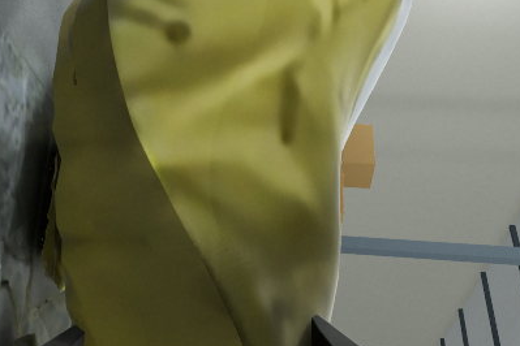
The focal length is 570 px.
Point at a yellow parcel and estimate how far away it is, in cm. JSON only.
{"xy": [239, 64], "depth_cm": 15.4}
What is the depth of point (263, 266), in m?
0.133
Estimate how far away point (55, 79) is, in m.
0.149
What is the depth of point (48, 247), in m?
0.619
